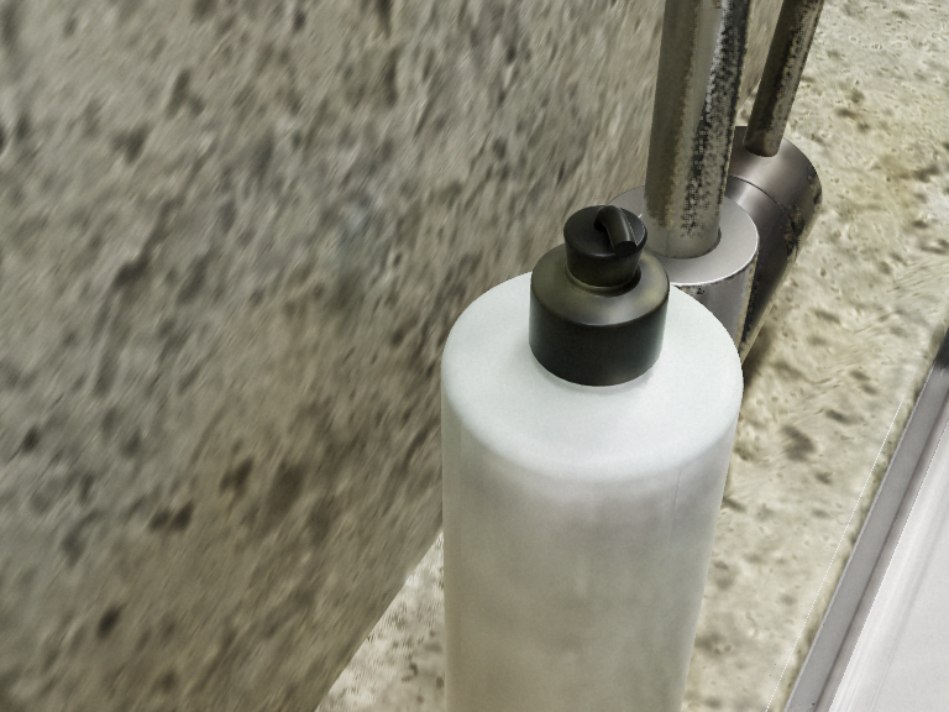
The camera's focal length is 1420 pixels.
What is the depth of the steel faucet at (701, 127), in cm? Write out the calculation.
Real size ~ 2.3 cm
Edge pixels: (652, 122), (733, 131)
Size in pixels = sqrt((733 - 652)**2 + (131 - 122)**2) = 81 px
Depth = focal length * real size / size in pixels = 1420 * 2.3 / 81 = 40.3 cm
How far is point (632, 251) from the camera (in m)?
0.255
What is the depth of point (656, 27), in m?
0.504
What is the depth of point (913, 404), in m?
0.527
